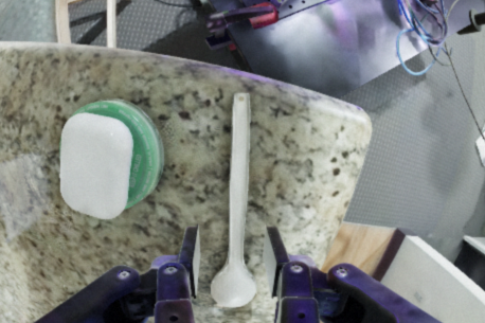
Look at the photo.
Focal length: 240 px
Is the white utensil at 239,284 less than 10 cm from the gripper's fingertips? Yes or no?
Yes.
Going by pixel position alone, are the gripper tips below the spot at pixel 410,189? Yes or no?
Yes.
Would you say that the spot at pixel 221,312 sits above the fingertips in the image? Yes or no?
No.
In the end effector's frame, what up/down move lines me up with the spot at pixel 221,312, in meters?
In the gripper's frame, the vertical correction needed to align with the spot at pixel 221,312 is 0.097 m down.
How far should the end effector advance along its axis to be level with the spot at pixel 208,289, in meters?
The spot at pixel 208,289: 0.028 m.
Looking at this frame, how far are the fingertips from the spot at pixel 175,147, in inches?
My estimate: 2.6 in.
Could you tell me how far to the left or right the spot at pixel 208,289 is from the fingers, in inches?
0.7 in left to line up with the spot at pixel 208,289.
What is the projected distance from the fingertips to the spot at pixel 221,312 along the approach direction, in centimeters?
2.8 cm ahead.
